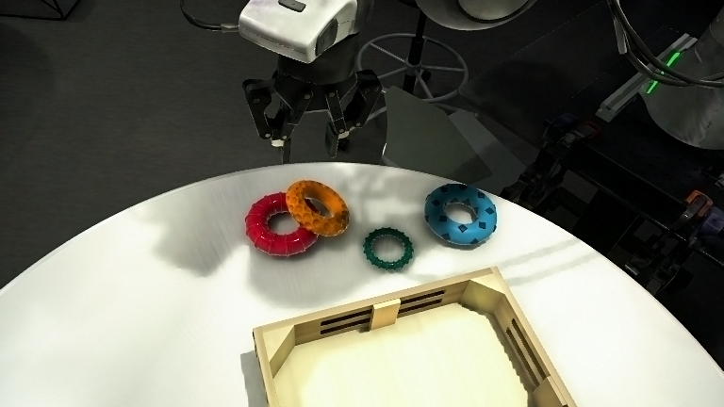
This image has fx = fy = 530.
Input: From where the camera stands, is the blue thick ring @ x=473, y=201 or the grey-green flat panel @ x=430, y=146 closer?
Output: The blue thick ring
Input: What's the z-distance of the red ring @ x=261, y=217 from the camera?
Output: About 66.0 cm
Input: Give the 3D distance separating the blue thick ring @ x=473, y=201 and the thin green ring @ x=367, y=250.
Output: About 16.4 cm
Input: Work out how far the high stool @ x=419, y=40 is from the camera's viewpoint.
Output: About 209.8 cm
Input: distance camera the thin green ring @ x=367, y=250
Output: About 65.6 cm
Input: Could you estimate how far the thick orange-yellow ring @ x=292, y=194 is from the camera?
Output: About 64.8 cm
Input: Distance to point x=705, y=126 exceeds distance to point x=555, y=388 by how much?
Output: About 24.9 cm
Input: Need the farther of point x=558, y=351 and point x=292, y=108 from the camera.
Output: Point x=558, y=351
